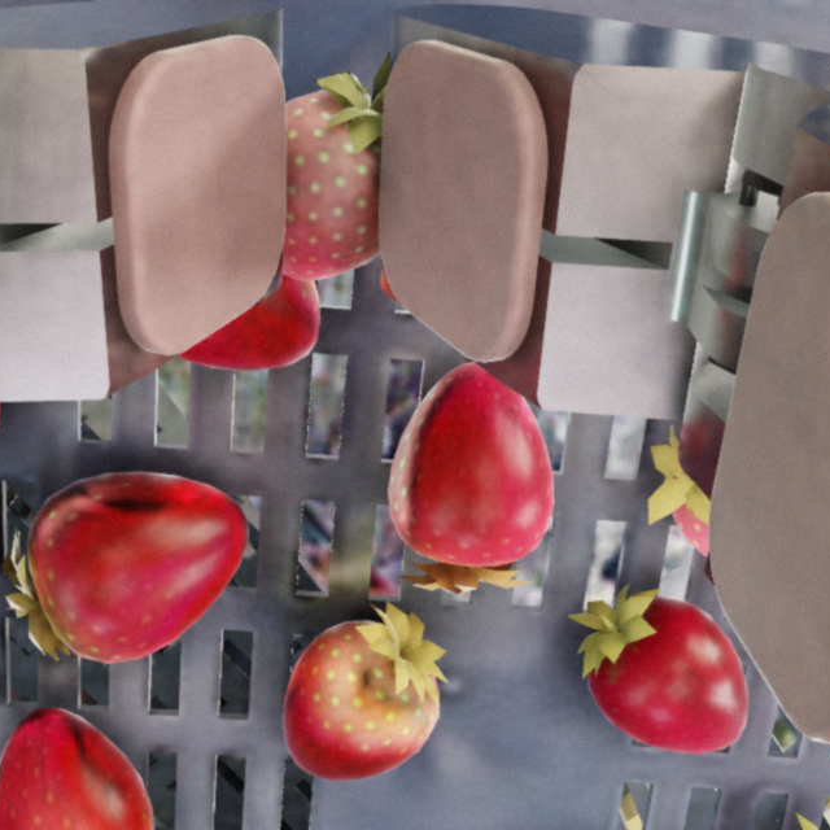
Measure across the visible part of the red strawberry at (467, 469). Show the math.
True size: about 3.8 cm
Edges: (454, 368), (483, 580)
Size in the image = sqrt((483 - 454)^2 + (580 - 368)^2) = 214 px
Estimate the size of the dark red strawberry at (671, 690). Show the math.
True size: about 3.3 cm
Edges: (621, 590), (703, 753)
Size in the image = sqrt((703 - 621)^2 + (753 - 590)^2) = 182 px
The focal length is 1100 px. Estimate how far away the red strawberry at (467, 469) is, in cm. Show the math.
Depth = focal length * true size / size in the image = 1100 * 3.8 / 214 = 19.5 cm
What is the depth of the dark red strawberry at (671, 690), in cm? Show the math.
Depth = focal length * true size / size in the image = 1100 * 3.3 / 182 = 19.9 cm
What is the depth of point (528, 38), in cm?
10.8
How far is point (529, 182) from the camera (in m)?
0.099
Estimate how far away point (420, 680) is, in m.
0.197
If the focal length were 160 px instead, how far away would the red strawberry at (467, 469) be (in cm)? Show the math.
Depth = focal length * true size / size in the image = 160 * 3.8 / 214 = 2.8 cm
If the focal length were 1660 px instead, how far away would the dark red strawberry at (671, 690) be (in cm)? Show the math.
Depth = focal length * true size / size in the image = 1660 * 3.3 / 182 = 30.1 cm
